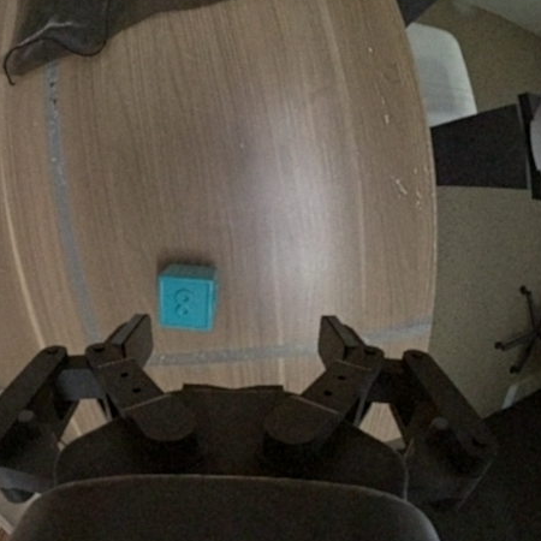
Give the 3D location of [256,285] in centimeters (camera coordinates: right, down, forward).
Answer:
(-1.6, 1.7, 34.4)

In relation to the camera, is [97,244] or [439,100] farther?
[439,100]

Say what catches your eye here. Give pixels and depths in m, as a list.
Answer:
- teal cube [195, 311]: 0.287 m

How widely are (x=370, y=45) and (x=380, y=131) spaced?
4.58 inches

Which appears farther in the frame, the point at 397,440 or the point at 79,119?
the point at 397,440

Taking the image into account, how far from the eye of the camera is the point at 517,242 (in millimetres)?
1330

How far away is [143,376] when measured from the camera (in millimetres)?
74

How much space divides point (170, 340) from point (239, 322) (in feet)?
0.299

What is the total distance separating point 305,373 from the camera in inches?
14.96

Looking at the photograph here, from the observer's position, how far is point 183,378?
36.6 centimetres

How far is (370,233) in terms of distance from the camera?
1.121 ft

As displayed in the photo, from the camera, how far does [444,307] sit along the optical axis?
4.473 ft

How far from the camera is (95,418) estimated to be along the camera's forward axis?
0.375 meters

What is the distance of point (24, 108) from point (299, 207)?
0.382m

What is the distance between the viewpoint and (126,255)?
0.320 m

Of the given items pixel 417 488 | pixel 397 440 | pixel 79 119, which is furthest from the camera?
pixel 397 440

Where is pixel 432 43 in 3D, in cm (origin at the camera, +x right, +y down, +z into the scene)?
(59.0, -76.0, 72.4)

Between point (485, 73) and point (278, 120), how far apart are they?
5.463ft
